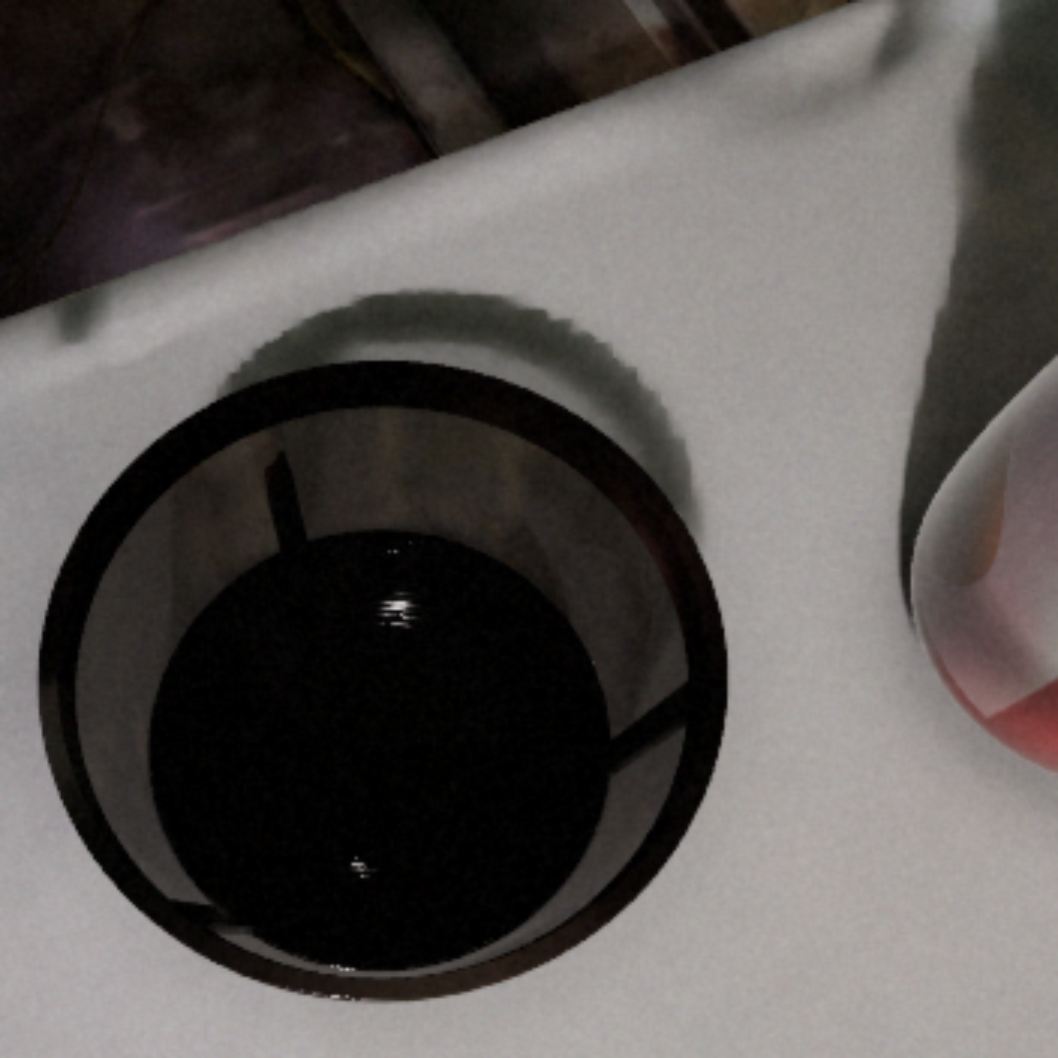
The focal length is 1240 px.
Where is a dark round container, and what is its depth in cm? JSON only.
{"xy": [407, 767], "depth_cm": 20.6}
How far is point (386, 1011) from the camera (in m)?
0.197
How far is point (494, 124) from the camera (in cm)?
131.1
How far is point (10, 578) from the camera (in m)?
0.221
